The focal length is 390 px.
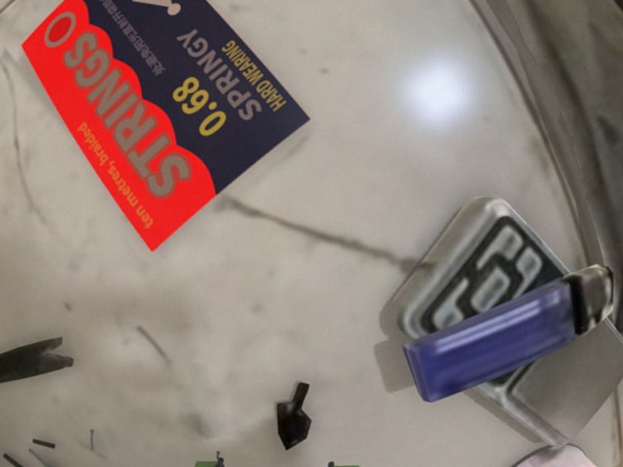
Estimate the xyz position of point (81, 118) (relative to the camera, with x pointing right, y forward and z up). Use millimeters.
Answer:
(-99, 143, 50)

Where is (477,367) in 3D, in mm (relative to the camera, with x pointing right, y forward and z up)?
(58, 124, -47)

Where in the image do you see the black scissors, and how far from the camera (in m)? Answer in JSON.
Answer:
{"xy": [28, 357], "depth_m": 0.147}

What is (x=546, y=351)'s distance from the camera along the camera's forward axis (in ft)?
0.402

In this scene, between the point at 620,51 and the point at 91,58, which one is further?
the point at 91,58

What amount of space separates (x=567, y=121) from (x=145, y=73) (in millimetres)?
175

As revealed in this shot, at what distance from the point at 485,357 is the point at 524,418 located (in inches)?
1.91

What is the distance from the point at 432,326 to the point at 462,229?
0.037 m

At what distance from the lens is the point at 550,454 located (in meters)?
0.147

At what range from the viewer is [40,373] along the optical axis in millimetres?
150

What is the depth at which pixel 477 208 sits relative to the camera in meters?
0.133

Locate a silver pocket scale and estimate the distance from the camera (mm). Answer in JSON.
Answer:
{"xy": [447, 287], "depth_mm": 132}

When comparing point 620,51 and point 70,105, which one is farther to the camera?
point 70,105

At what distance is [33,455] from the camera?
6.08 inches

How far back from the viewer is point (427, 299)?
13.3 cm

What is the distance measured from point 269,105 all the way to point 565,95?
0.121 m

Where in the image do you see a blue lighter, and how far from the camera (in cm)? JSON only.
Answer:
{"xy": [521, 334], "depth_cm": 12.2}

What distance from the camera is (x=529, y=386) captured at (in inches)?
5.22

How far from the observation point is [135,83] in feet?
0.464
